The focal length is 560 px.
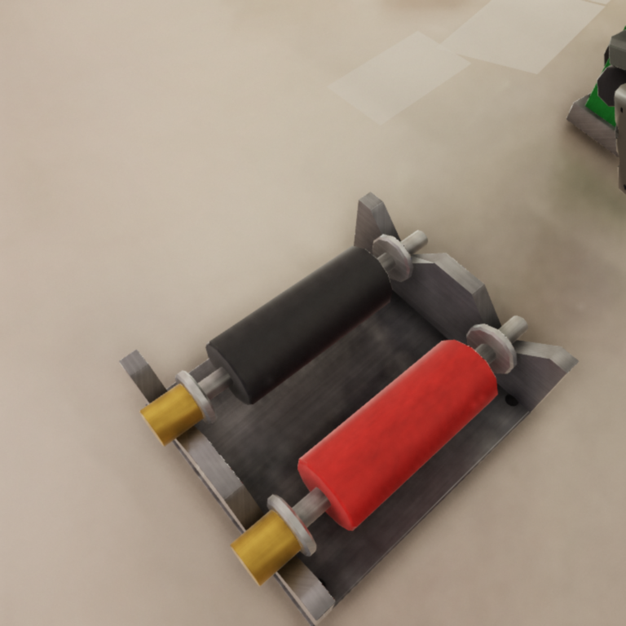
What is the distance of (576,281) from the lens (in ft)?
0.84

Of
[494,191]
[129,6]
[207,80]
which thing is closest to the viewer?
[494,191]

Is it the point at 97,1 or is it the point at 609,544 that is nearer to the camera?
the point at 609,544

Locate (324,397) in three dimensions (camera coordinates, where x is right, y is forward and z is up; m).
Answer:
(0.004, 0.217, -0.033)

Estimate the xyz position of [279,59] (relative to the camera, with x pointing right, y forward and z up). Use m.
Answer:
(-0.020, 0.338, 0.154)

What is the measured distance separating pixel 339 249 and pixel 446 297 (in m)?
0.07

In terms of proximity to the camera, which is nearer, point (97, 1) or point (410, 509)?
point (410, 509)

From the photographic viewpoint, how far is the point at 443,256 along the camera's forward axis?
208mm

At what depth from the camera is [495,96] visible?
32.1 centimetres

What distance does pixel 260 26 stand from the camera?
35.5 centimetres

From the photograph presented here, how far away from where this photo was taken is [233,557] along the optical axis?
19.5 cm

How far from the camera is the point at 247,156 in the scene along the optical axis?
296 mm

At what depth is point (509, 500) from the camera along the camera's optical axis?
0.672 ft

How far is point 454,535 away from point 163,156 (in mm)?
228

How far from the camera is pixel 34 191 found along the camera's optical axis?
0.28 meters

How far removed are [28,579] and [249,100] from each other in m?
0.26

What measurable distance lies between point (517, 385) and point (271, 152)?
0.17m
